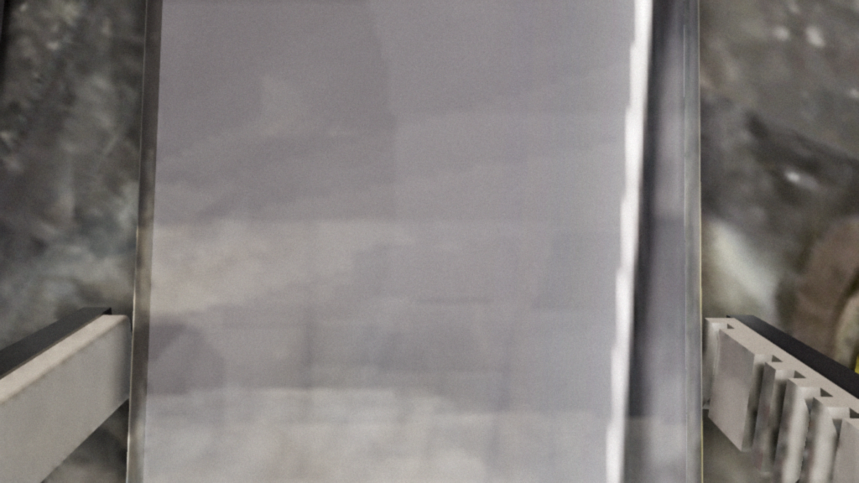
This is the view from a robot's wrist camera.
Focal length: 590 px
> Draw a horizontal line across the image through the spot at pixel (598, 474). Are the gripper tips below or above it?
Above.
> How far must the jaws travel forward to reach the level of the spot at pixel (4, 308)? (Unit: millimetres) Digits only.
13
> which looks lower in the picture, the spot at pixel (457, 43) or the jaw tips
The jaw tips.
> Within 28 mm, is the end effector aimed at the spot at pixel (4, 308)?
Nope.
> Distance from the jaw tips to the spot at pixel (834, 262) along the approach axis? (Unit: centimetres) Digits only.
1.7
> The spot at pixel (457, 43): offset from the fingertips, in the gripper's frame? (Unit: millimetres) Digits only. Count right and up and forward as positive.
[5, 41, 6]
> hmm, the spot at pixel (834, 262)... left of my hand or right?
right
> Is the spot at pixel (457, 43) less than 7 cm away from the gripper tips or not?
Yep.
